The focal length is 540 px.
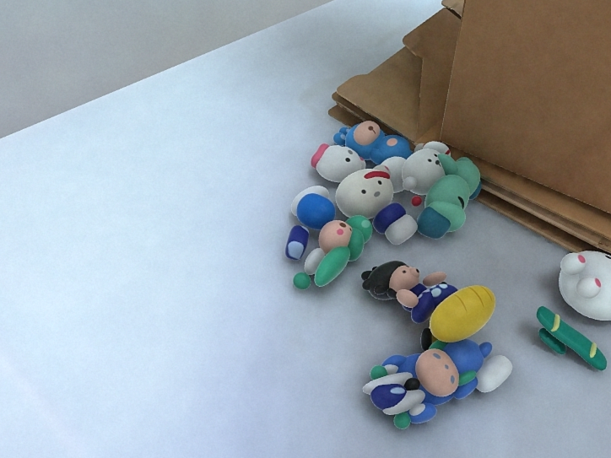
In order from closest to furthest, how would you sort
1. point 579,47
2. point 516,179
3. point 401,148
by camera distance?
1. point 579,47
2. point 516,179
3. point 401,148

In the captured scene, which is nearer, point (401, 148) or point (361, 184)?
point (361, 184)

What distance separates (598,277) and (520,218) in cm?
7.8

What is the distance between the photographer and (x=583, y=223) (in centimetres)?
35.3

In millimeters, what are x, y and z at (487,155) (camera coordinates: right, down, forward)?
(131, -53, 388)

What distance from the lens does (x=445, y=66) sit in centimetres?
45.7

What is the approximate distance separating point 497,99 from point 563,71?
47mm

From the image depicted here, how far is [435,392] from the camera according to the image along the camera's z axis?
275mm

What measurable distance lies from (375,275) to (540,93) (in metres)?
0.15

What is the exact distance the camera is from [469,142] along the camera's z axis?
39.2 cm

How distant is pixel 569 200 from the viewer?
367mm

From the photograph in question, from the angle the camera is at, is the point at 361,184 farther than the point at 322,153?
No

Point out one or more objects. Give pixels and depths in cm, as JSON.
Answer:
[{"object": "blue toy figurine", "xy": [401, 379], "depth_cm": 27.9}, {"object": "white bear figurine", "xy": [400, 172], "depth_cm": 39.2}, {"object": "dinosaur figurine", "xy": [442, 204], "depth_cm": 35.6}]

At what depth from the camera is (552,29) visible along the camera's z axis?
306 mm

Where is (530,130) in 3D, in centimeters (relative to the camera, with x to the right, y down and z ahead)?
(14.8, -6.5, 35.3)

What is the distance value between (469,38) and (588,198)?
13.1 centimetres

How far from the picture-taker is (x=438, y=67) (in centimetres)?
45.5

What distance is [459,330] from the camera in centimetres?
27.6
